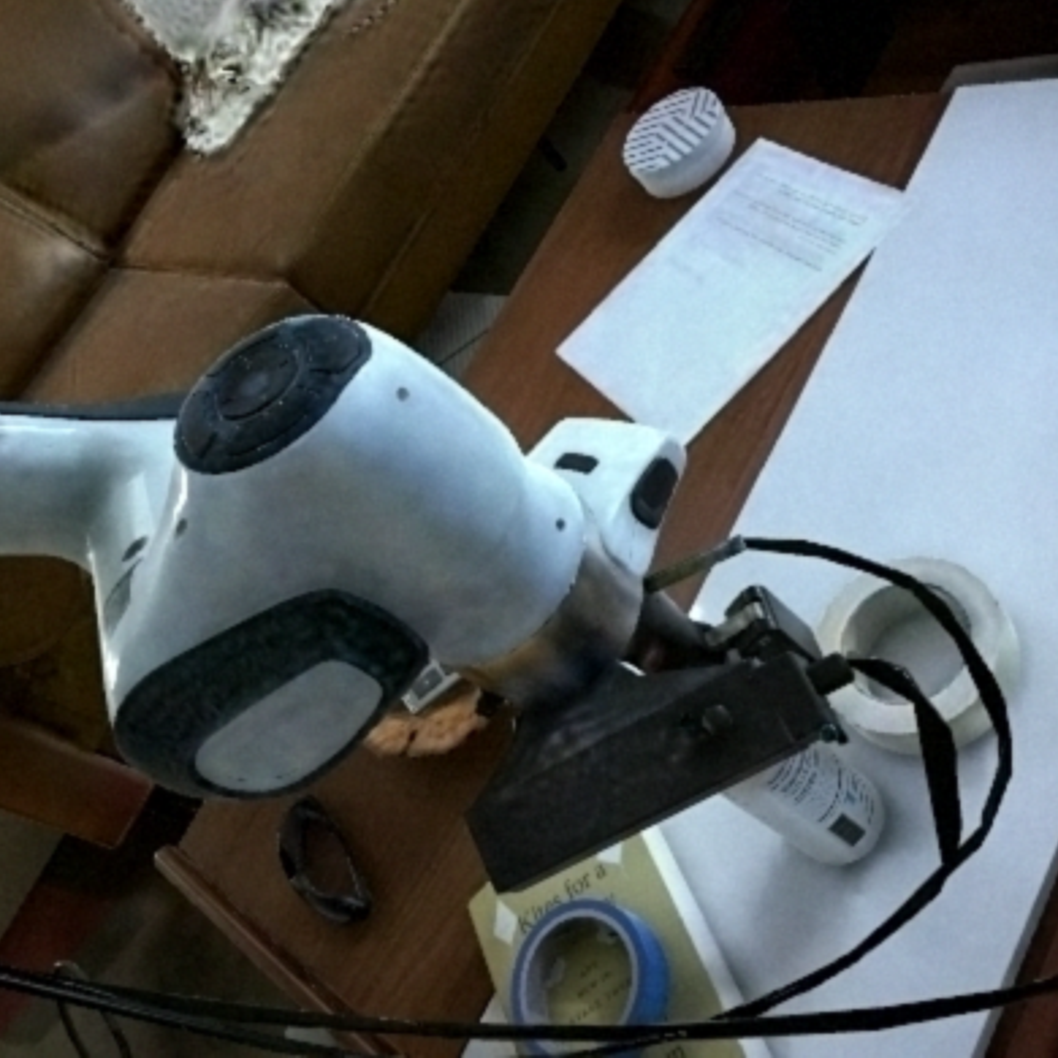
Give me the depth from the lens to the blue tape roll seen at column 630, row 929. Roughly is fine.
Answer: 0.66 metres
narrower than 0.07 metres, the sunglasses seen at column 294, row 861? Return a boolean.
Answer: true
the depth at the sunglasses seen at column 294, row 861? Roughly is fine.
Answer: 0.92 metres
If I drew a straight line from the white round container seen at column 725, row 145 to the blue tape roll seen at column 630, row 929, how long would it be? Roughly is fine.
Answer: 0.73 metres
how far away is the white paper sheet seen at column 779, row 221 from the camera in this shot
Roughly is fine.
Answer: 0.98 metres
